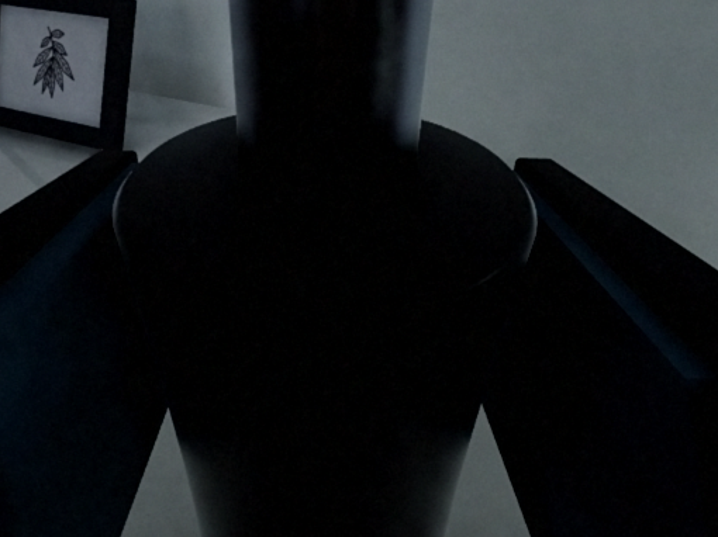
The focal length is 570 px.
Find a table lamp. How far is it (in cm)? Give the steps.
Pixel: (351, 231)
Opposite edges: (120, 247), (531, 247)
Apparent size = 531 - 120 = 411 px
Actual size ≈ 2.9 cm
Distance from the camera = focal length * actual size / apparent size = 570 * 2.9 / 411 = 4.0 cm
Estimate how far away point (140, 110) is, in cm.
53.7
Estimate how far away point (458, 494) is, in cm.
21.2
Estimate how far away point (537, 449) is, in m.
0.053
